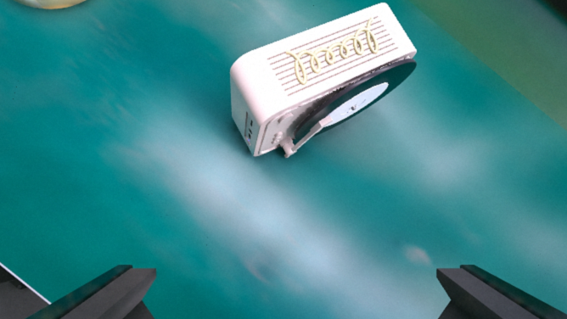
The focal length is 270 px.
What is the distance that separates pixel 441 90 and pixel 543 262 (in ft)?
0.679

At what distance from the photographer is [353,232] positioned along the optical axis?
0.246 metres

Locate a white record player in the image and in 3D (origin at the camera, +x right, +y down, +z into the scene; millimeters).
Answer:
(322, 89), at (24, -42, 164)

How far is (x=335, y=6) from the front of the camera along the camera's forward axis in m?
0.304

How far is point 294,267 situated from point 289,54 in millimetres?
169

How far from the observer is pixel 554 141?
0.312 metres

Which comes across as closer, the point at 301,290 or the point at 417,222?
the point at 301,290

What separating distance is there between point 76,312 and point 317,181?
0.209m

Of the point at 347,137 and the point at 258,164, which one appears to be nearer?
the point at 258,164

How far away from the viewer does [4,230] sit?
203 mm

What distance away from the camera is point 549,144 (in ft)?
1.014

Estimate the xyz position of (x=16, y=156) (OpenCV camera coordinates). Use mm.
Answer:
(-208, -2, 217)

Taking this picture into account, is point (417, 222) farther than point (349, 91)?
Yes

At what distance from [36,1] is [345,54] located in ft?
0.874

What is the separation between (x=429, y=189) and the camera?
0.270 m

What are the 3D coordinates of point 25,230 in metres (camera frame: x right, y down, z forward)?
(-0.192, 0.053, 0.206)

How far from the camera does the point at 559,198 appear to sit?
0.294 metres

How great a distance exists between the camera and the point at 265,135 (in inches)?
7.31
